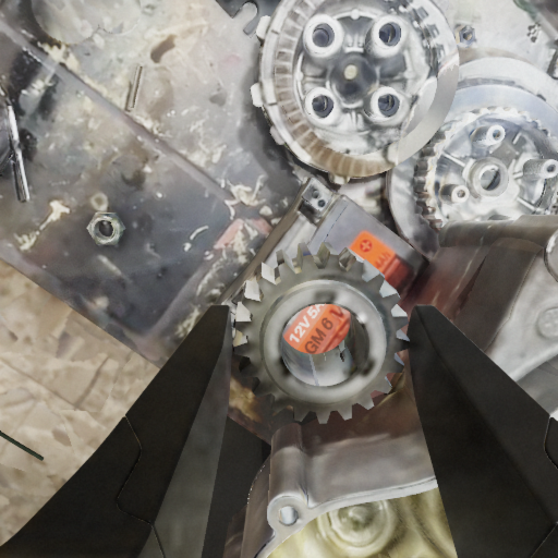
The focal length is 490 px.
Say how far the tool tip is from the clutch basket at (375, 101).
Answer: 8.2 inches
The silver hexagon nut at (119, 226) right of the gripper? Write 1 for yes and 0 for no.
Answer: 0
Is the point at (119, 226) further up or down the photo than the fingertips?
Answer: up
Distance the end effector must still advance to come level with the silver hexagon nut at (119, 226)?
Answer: 7.3 inches
